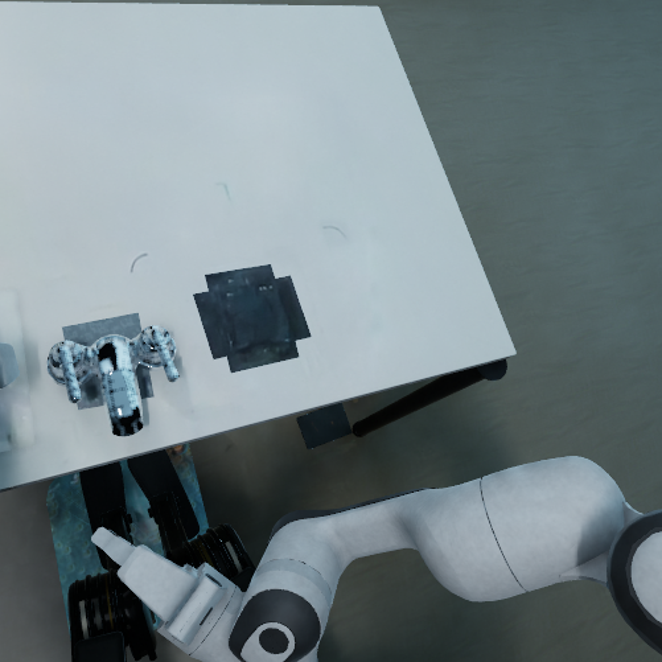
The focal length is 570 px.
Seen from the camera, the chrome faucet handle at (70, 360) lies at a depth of 64.0 centimetres.
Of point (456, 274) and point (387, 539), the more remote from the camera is point (456, 274).
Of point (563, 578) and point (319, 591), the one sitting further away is point (319, 591).
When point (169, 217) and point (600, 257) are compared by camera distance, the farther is point (600, 257).
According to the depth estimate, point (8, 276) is 73.1 centimetres from the camera.
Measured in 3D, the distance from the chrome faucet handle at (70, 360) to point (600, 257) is 185.9 centimetres.
